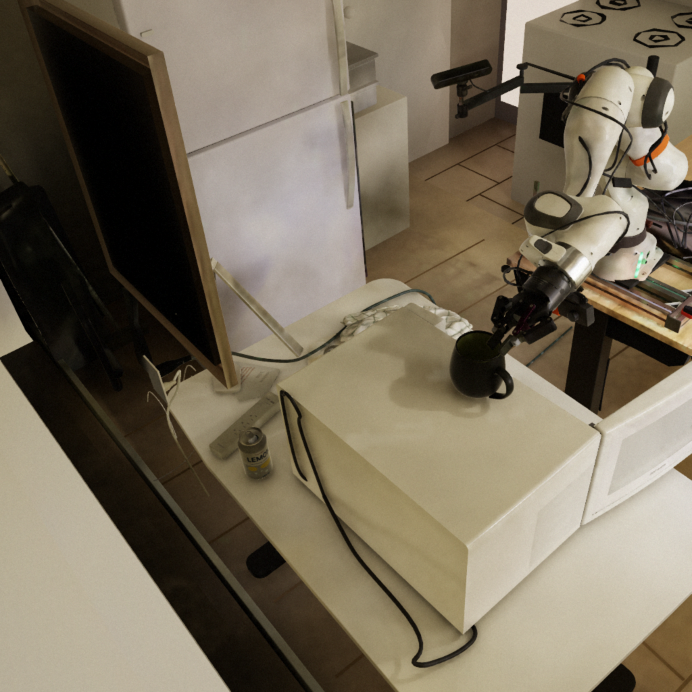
the spot at pixel x=229, y=129 distance to camera = 235 centimeters
viewer distance to the black mug located at x=471, y=364 = 135 centimeters
more remote of the white microwave located at x=478, y=520 and the power strip located at x=257, y=415 = the power strip
the can located at x=261, y=461 or the sheet located at x=260, y=378 in front = the can
farthest of the spot at pixel x=340, y=679 and the spot at pixel x=196, y=467 = the spot at pixel x=196, y=467
depth reading for the spot at pixel x=280, y=161 = 253 centimeters
depth at the spot at pixel x=666, y=413 = 143 centimeters
Euclidean distance the white microwave located at x=478, y=520 to the can located at x=261, y=461 = 60 centimeters
